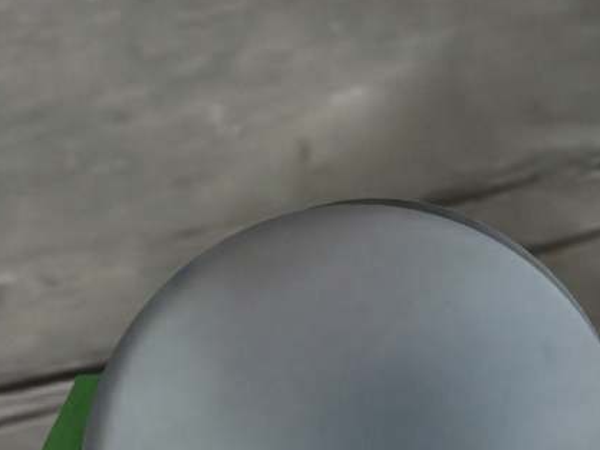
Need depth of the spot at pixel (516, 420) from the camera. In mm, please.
111 mm

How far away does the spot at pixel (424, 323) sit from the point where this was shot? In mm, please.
111 mm

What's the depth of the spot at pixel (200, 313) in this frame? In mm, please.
114 mm

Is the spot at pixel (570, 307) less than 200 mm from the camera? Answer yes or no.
Yes

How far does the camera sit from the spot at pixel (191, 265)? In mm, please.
116 mm

